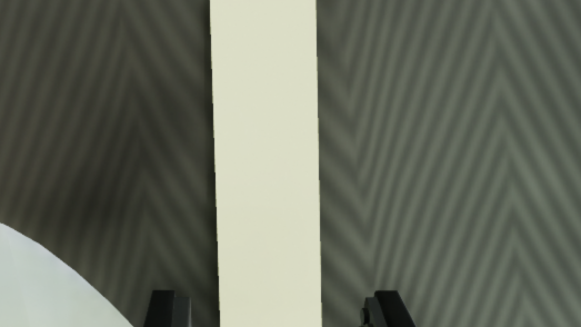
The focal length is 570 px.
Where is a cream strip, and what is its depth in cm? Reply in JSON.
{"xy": [258, 236], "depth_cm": 13.8}
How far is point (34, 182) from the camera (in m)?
0.141
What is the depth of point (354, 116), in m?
0.138
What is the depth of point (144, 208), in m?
0.141
